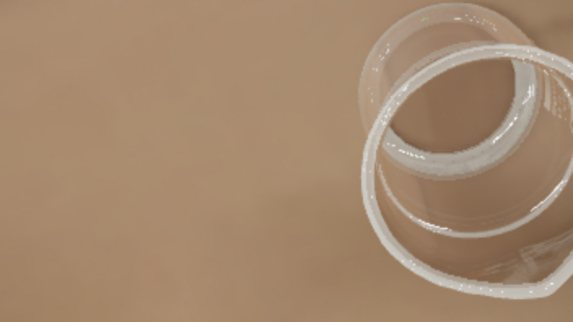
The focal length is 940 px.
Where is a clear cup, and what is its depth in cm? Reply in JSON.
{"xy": [469, 194], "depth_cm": 19.6}
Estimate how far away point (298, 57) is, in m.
0.228
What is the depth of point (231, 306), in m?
0.254
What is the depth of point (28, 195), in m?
0.243
